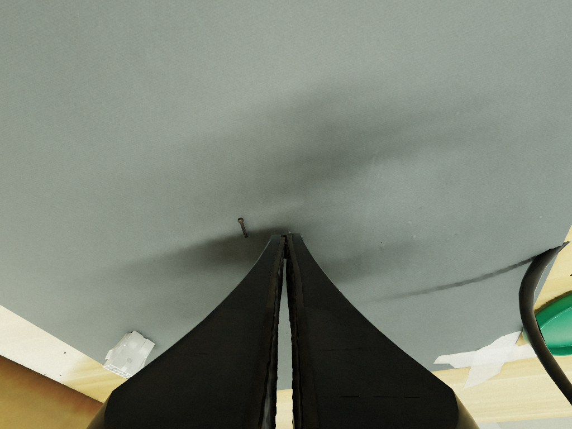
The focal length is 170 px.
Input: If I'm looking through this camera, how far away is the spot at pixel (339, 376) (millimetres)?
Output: 26 mm
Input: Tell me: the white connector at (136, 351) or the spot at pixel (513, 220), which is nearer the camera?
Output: the spot at pixel (513, 220)
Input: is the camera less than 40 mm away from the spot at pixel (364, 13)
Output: no
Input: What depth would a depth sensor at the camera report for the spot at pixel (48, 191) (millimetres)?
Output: 94 mm
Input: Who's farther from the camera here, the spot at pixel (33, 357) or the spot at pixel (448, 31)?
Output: the spot at pixel (33, 357)
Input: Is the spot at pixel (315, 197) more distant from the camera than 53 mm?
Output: yes
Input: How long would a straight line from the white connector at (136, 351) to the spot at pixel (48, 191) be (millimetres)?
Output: 143 mm
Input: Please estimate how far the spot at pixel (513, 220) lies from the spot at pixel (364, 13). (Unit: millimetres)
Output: 130 mm
